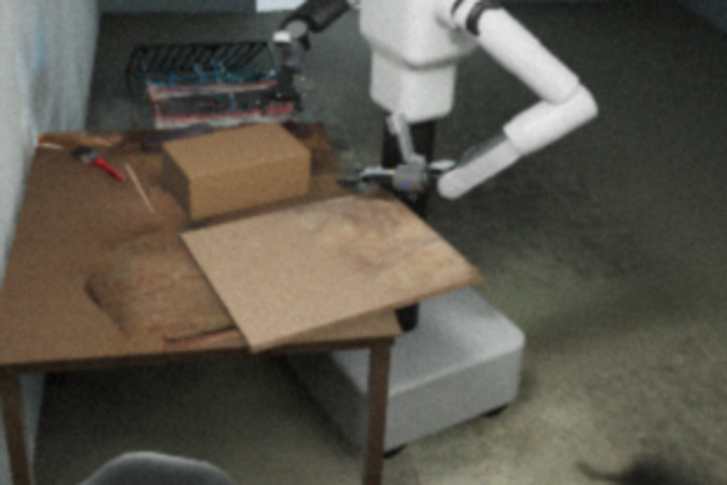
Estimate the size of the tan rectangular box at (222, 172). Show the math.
Actual span ≈ 35.9 cm
Endpoints: (165, 184), (310, 155)
Span in pixels = √((310 − 165)² + (184 − 155)²) = 148 px
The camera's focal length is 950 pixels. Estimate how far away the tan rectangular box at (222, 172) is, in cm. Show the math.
Distance from the camera = focal length × actual span ÷ span in pixels = 950 × 35.9 ÷ 148 = 230.4 cm
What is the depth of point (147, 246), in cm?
210.8
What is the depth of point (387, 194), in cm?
229.2
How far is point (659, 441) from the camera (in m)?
2.562
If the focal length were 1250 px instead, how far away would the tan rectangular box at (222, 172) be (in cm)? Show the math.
Distance from the camera = focal length × actual span ÷ span in pixels = 1250 × 35.9 ÷ 148 = 303.2 cm
